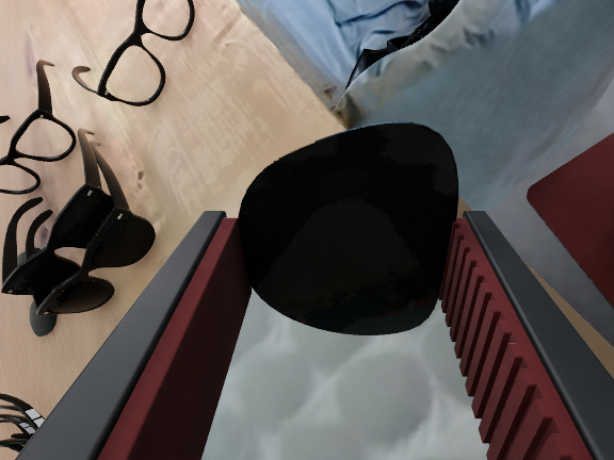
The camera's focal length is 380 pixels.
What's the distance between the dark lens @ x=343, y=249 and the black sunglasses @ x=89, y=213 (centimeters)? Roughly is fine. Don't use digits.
thirty-six centimetres
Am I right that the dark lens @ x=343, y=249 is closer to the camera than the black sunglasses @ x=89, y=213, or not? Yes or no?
yes
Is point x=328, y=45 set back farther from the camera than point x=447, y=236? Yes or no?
yes
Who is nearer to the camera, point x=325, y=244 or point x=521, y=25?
point x=325, y=244
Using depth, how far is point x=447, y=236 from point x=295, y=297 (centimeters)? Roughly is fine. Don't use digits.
four centimetres
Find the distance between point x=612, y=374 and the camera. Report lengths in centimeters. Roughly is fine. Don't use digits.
sixteen centimetres
